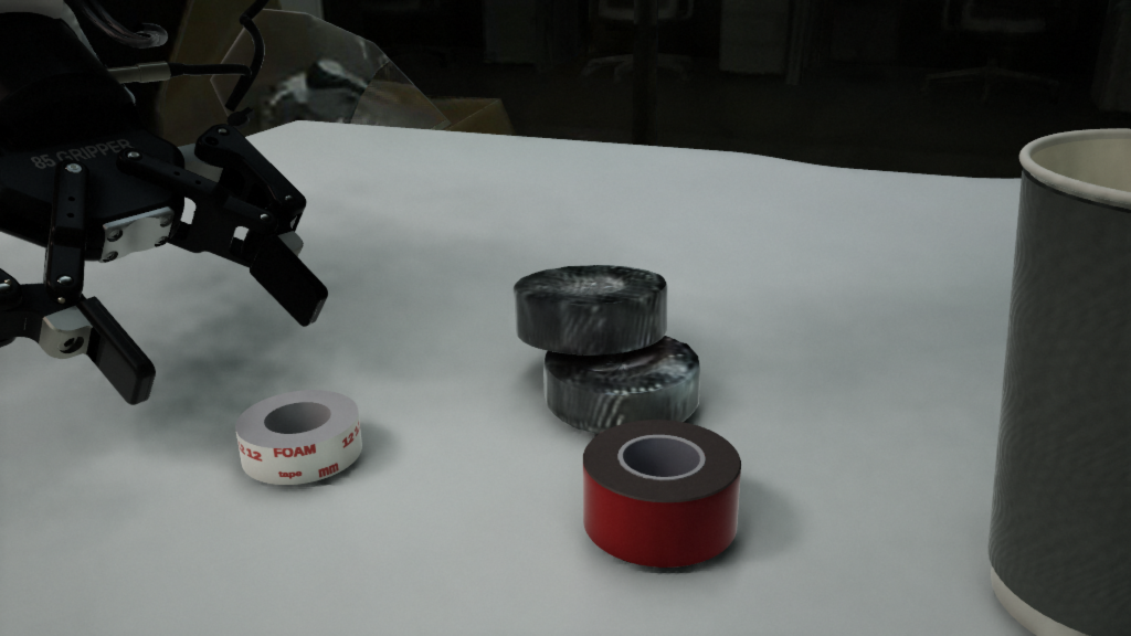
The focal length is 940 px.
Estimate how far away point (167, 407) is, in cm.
40.9
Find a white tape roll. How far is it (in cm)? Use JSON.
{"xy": [279, 452], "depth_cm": 34.3}
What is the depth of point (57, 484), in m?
0.354
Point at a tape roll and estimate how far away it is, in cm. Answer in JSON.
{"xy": [666, 479], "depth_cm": 30.2}
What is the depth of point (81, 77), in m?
0.378
